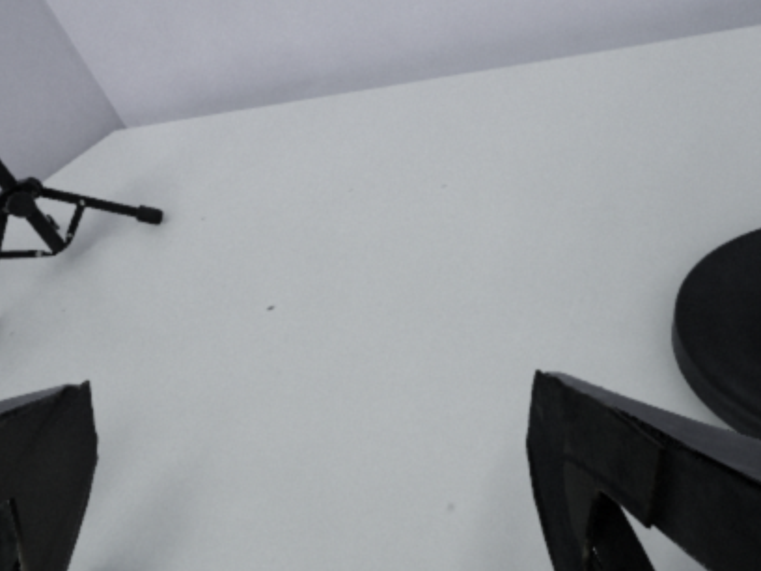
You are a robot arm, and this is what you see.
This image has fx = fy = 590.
TCP aim correction toward the point at 262,493 (inches; positive means right and up): [-1, -5]
the point at 431,320 from gripper fingertips (inches): 8
fingertip approach distance the point at 262,493 (inches): 5
